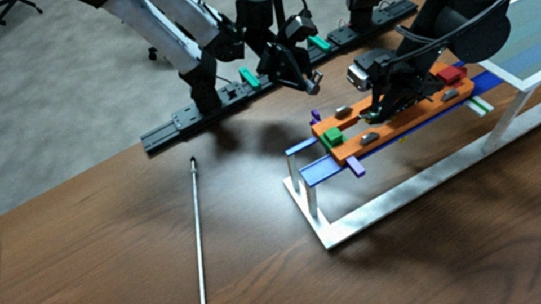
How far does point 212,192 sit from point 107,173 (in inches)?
11.40

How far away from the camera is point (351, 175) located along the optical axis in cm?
64.6

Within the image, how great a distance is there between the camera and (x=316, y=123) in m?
0.52

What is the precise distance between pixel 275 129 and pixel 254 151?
79mm

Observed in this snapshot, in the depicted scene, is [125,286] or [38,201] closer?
[125,286]

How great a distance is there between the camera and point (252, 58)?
7.015 feet

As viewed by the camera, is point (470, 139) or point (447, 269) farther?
point (470, 139)

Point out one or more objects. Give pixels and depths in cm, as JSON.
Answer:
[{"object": "block", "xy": [338, 137], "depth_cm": 48.5}, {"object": "framed glass panel", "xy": [520, 56], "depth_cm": 49.9}, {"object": "orange wooden beam", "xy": [415, 111], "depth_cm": 50.4}, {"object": "rod", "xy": [193, 159], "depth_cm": 72.7}]

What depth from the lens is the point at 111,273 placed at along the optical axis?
0.61m

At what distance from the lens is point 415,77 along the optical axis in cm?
42.2

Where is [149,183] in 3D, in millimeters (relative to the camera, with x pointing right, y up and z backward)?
(-285, -75, -723)

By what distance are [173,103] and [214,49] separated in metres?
1.47

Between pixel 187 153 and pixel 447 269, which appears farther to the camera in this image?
pixel 187 153

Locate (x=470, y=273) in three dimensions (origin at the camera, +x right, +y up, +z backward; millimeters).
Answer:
(334, -204, -501)

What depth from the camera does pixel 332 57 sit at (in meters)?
0.88

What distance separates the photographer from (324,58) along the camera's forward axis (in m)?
0.87

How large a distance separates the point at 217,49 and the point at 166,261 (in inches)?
17.13

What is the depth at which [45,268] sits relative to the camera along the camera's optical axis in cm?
63.8
